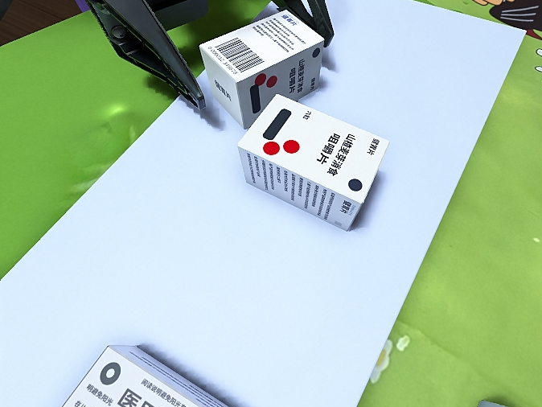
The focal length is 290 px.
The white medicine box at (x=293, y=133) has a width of 66 mm.
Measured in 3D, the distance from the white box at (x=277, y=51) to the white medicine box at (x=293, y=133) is 61 mm.
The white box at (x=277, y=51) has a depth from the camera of 174 mm.
